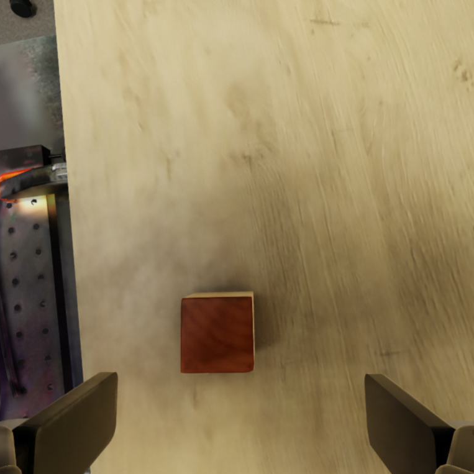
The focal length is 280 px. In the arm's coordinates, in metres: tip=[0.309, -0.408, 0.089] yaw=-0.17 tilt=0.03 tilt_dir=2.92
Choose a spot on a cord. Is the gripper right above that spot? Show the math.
Cord: at (4, 333)
Going straight down, the gripper lands at: (244, 359)
Error right in the image ≈ -0.227 m
Error up in the image ≈ -0.012 m (measured in the arm's xy plane; from this camera angle, the point appears above the landing spot)
Image right, in the arm's axes = (cos(yaw), sin(yaw)) = (cos(-0.17), sin(-0.17)) = (0.986, -0.169)
Image up, in the arm's axes = (-sin(yaw), cos(yaw)) = (0.169, 0.986)
Move = error right × image right + error up × image up = -0.227 × (0.986, -0.169) + (-0.012) × (0.169, 0.986) = (-0.226, 0.027) m
Target = tip + move = (0.309, -0.408) + (-0.226, 0.027) = (0.083, -0.381) m
Distance to move = √((-0.226)² + 0.027²) = 0.228 m
Lined up (within 0.02 m)? 0.228 ≥ 0.02, so no
